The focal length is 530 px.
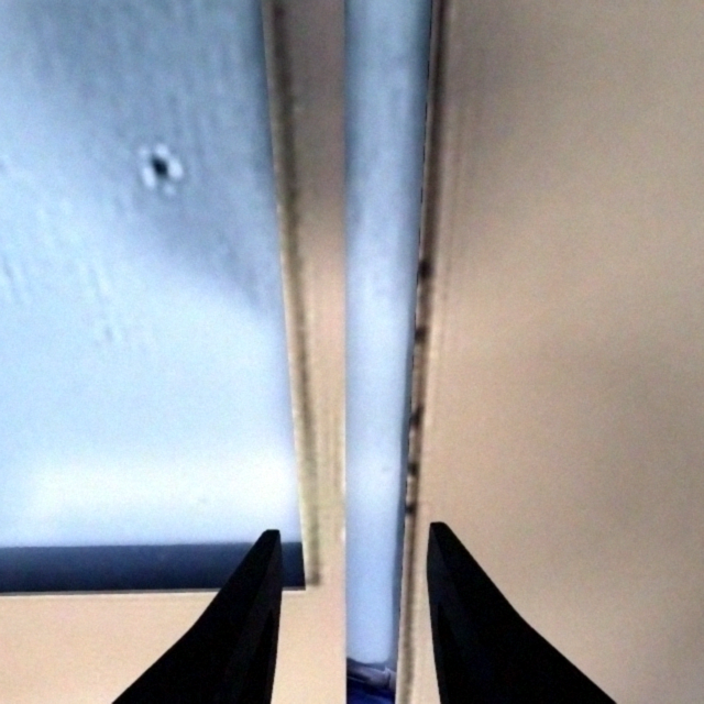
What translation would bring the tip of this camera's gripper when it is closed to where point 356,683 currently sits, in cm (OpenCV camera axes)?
(0.2, 9.2, 10.1)

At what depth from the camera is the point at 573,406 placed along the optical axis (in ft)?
0.490

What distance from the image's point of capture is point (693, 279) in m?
0.134

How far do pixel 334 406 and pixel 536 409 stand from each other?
5.7cm

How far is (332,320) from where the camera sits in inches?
5.43

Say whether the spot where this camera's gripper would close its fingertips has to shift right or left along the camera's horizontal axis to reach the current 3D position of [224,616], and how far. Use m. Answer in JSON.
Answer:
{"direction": "left", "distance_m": 0.020}

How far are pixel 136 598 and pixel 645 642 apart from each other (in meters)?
0.180

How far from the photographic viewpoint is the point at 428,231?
12.9 cm

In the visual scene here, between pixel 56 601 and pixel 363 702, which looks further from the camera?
pixel 363 702

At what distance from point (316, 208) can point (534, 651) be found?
98 mm

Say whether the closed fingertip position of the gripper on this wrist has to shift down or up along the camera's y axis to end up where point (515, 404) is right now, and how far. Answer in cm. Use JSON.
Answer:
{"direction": "up", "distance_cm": 2.7}

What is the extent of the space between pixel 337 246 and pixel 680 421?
0.110m

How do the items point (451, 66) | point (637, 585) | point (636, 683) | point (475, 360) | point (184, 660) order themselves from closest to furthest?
point (184, 660), point (451, 66), point (475, 360), point (637, 585), point (636, 683)

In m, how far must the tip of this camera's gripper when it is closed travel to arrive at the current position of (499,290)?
0.072

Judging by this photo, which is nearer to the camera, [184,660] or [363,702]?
[184,660]

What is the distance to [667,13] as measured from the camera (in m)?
0.110

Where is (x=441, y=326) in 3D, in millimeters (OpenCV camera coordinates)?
(23, -7, 139)

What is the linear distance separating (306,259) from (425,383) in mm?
47

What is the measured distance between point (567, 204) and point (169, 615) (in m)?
0.179

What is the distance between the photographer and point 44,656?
19.1 centimetres

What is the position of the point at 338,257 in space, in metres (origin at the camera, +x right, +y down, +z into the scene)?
(-0.003, -0.023, 0.131)

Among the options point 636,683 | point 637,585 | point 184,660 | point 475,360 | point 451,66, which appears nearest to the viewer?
point 184,660

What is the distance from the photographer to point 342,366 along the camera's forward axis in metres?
0.144

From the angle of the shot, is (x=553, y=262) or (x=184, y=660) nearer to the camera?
(x=184, y=660)

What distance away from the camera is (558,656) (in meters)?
0.067

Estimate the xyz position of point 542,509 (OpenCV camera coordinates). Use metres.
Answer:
(0.059, 0.049, 0.165)

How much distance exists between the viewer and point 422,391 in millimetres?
147
